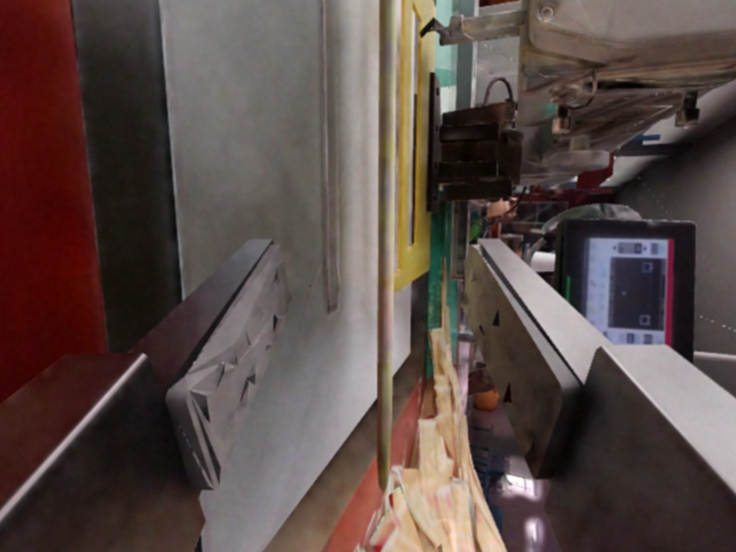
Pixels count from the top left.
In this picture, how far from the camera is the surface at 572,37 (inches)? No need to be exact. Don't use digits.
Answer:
Eight inches
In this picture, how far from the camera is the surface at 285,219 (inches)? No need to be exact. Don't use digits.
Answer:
Seven inches
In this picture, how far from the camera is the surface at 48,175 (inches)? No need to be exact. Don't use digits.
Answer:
Four inches
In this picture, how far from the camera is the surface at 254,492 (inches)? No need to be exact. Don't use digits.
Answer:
Seven inches
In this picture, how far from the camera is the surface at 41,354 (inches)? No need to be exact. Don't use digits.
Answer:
Four inches
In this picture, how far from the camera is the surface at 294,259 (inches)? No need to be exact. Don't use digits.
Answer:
Seven inches
